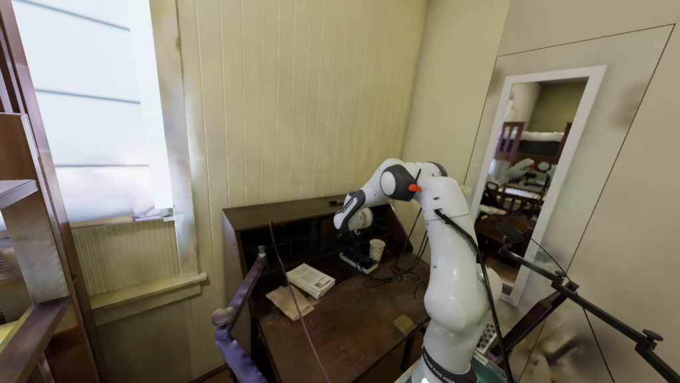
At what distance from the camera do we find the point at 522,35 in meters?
1.179

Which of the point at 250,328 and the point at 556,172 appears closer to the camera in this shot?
the point at 250,328

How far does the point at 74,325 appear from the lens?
55.2 cm

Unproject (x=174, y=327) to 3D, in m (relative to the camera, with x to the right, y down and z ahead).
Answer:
(-0.864, 0.709, 1.098)

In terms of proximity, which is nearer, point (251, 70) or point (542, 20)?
point (251, 70)

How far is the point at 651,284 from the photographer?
921 mm

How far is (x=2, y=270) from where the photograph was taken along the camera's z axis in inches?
26.83

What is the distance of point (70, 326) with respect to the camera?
54.8cm

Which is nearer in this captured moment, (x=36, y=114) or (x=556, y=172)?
(x=36, y=114)

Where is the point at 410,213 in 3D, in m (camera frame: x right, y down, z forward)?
(0.625, 0.191, 1.859)

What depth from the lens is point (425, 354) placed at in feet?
1.915

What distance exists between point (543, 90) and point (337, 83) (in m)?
1.118

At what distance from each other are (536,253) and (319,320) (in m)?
1.264

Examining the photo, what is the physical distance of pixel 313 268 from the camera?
1.050 m

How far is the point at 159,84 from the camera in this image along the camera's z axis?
81.4 cm

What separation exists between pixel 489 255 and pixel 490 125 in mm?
842

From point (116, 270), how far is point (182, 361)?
64.8cm

